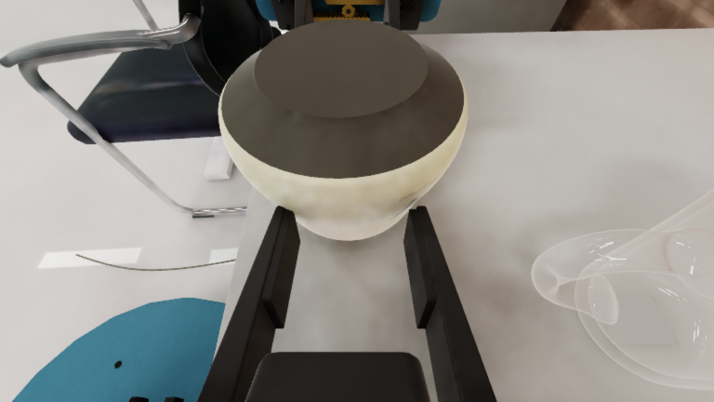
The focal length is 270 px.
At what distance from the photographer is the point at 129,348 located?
0.538 metres

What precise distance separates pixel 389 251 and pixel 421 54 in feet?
0.349

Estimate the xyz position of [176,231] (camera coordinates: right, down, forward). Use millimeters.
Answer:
(-663, 111, 1002)

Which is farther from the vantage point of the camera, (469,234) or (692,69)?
(692,69)

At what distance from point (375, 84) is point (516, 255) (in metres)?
0.133

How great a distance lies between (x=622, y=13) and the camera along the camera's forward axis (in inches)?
21.09

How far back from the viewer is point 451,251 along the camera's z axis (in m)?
0.166

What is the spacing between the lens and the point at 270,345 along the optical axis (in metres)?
0.093

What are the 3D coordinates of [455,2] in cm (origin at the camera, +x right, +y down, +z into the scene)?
(19.9, -40.2, 55.3)

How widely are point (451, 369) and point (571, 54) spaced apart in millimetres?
346

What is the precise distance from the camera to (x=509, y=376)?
13.2 cm

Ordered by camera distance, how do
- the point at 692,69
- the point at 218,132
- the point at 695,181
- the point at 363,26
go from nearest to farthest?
the point at 363,26 → the point at 695,181 → the point at 692,69 → the point at 218,132

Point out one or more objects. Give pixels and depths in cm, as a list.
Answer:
- flower pot (323, 146): 9.3 cm
- black chair (143, 88): 73.7 cm

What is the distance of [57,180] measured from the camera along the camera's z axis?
1135 mm

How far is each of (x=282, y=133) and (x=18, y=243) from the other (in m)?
1.496

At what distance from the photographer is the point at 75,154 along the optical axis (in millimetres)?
1213

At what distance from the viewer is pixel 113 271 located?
92.3cm

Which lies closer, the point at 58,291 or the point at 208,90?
the point at 208,90
